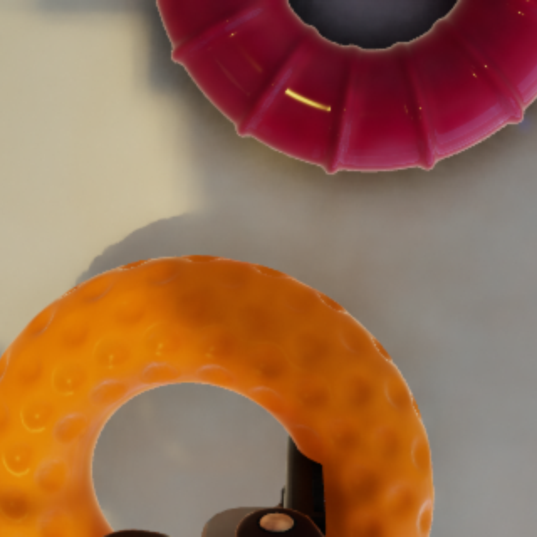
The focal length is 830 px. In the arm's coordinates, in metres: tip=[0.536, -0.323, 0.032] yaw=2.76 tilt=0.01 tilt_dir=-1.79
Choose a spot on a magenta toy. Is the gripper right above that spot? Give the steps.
Magenta toy: pixel (282, 76)
Where the gripper would land: (421, 397)
Error right in the picture ≈ -0.035 m
Error up in the picture ≈ 0.076 m
Picture right, in the arm's axes = (cos(yaw), sin(yaw)) = (cos(2.76), sin(2.76)) = (-0.928, 0.372)
Picture up, in the arm's axes = (-sin(yaw), cos(yaw)) = (-0.372, -0.928)
Move = error right × picture right + error up × picture up = -0.035 × (-0.928, 0.372) + 0.076 × (-0.372, -0.928) = (0.004, -0.084) m
Target = tip + move = (0.536, -0.323) + (0.004, -0.084) = (0.540, -0.407) m
Distance to move = √(0.004² + (-0.084)²) = 0.084 m
Lined up (within 0.02 m)? 0.084 ≥ 0.02, so no
